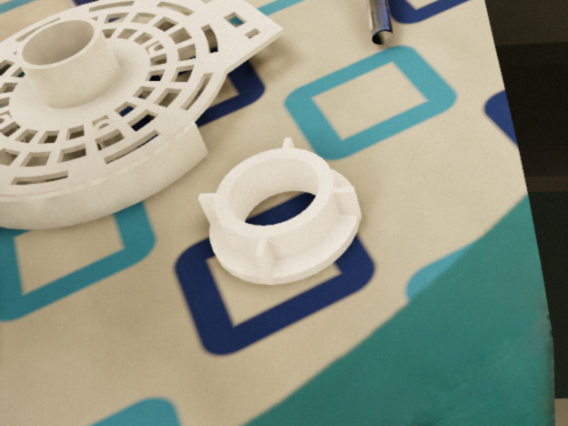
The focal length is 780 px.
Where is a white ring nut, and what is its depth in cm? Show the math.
Position in the image: (246, 258)
Edge pixels: (214, 252), (347, 180)
Span in the image = sqrt((347 - 214)^2 + (252 - 180)^2) = 151 px
Actual span: about 4.4 cm
Depth = focal length * actual span / span in the image = 780 * 4.4 / 151 = 22.7 cm
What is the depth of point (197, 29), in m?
0.283
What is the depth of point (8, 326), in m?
0.220
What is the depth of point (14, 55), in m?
0.295
